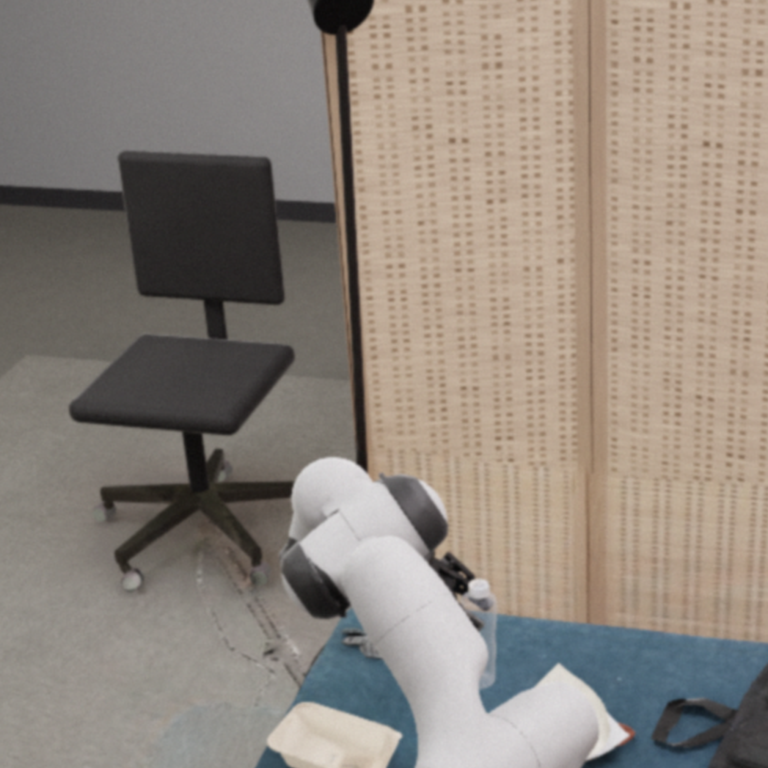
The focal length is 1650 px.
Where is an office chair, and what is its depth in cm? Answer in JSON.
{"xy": [217, 399], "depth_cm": 415.4}
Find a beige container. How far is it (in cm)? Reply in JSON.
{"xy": [305, 751], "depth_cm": 249.8}
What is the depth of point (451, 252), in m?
2.98
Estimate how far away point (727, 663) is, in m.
2.65
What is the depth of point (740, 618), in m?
3.24
